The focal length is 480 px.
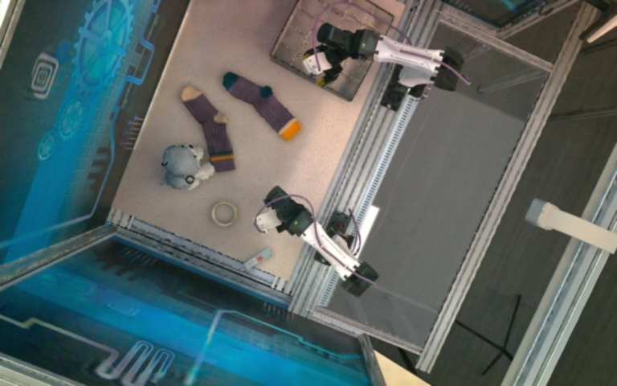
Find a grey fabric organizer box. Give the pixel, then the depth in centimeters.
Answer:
(281,63), 165.5 centimeters

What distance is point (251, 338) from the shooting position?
4.721 feet

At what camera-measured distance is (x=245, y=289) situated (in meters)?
1.827

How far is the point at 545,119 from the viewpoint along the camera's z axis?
175.0 cm

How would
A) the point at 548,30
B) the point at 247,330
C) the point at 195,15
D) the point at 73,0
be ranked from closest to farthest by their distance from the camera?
the point at 73,0 → the point at 247,330 → the point at 195,15 → the point at 548,30

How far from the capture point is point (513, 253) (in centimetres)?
260.7

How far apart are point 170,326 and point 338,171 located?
79.8 cm

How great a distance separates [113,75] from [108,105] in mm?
93

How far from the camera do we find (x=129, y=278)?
1493 mm

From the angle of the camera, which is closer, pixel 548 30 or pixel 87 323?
pixel 87 323

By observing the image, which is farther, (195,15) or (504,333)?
(504,333)

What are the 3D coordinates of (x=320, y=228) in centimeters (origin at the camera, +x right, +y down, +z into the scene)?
(3.6, 10.2, 137.6)

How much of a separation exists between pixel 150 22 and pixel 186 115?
0.367 meters

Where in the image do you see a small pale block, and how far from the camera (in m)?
(252, 263), 1.763 m

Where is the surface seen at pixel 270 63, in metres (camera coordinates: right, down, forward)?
(-0.136, -0.461, 1.710)

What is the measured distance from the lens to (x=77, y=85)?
117.2 centimetres

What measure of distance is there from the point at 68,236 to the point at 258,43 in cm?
89.3

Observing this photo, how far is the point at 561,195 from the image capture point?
2582mm

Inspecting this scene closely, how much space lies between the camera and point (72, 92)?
1.162 metres

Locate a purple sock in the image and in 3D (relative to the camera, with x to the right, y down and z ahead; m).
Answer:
(262,101), at (-0.164, -0.323, 1.707)
